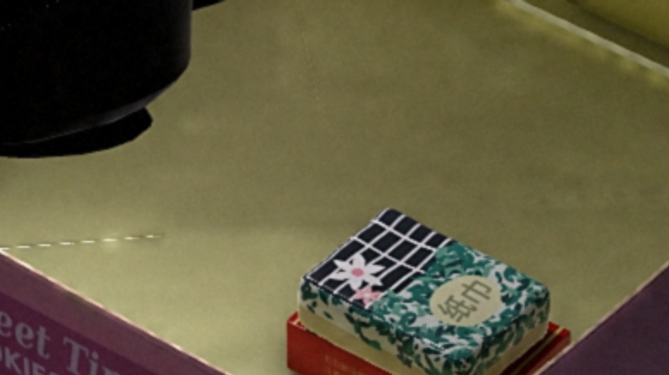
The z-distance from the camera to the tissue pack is 7.9 feet.
